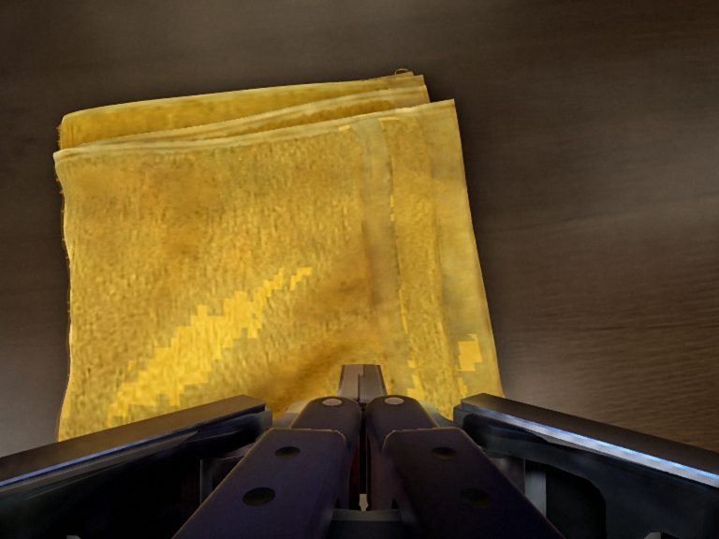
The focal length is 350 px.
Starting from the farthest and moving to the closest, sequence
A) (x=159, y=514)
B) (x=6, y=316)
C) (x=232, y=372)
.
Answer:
(x=6, y=316) → (x=232, y=372) → (x=159, y=514)

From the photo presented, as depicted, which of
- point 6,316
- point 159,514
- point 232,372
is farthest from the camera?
point 6,316

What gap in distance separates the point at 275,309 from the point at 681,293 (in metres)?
0.183

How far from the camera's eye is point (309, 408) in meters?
0.070

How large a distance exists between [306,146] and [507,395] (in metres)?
0.142

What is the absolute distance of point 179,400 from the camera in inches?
4.91

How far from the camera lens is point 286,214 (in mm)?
144

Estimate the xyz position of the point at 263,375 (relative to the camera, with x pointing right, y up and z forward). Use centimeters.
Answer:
(-3.6, -4.0, 13.1)

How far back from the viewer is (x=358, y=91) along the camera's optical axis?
0.507ft

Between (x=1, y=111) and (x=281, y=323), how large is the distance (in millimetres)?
166

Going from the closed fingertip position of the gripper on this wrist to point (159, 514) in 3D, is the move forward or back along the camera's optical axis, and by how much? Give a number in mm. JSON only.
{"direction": "back", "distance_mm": 57}

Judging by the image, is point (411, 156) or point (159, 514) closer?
point (159, 514)

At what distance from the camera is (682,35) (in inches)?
6.52

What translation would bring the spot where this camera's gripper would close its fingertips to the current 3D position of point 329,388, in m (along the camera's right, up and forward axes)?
(-0.014, -0.008, 0.030)

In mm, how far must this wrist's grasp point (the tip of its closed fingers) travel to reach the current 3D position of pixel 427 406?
38

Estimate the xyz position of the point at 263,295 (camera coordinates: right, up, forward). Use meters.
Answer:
(-0.039, -0.010, 0.142)

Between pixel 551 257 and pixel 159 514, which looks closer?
pixel 159 514

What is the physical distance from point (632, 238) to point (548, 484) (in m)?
0.146

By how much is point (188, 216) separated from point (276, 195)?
0.128 ft

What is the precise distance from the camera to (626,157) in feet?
0.538

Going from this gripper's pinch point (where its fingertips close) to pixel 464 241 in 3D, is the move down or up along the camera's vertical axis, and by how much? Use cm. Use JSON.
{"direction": "up", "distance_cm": 5.3}

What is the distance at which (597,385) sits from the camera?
161 millimetres

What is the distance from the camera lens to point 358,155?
0.461 feet

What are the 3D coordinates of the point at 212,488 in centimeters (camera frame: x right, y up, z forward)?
(-2.5, -3.7, 5.9)

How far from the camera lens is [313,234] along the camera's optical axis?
14.3 cm
